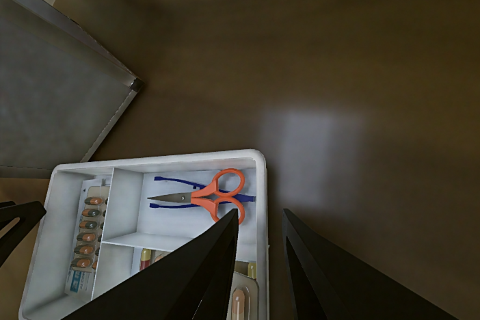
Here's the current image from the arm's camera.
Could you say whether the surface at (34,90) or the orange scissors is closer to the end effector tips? orange scissors
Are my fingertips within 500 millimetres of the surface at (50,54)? Yes.
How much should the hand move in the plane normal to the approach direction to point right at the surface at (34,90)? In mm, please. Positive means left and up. 203, 74
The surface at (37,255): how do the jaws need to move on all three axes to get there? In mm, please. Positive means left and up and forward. 218, -78, 40
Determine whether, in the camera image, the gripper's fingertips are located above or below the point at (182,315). Above.
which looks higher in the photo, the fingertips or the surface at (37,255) The fingertips.
